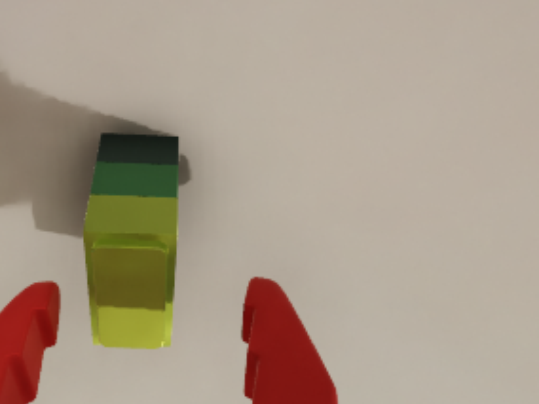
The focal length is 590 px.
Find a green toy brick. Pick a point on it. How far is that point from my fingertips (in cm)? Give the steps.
Where the fingertips would meet: pixel (147, 288), depth ≈ 10.8 cm
Green toy brick: pixel (118, 257), depth ≈ 9.9 cm
Ahead = object depth - fingertip depth = 9.9 - 10.8 = -0.9 cm
Right of the fingertips ≈ -0.4 cm
Down from the fingertips ≈ -0.6 cm
Straight-line distance = √(ahead² + right² + down²) = √((-0.9)² + (-0.4)² + (-0.6)²) = 1.2 cm
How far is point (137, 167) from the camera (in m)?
0.111
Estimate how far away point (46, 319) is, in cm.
10.0
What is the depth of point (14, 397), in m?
0.092
